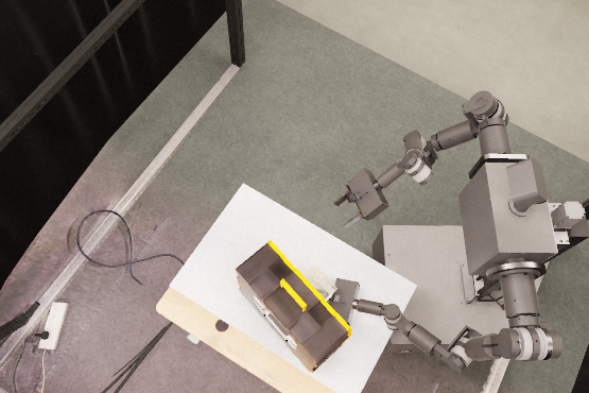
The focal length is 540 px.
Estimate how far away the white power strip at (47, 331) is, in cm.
238.0
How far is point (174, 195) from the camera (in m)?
2.83
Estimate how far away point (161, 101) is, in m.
3.05
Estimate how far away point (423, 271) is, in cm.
240.9
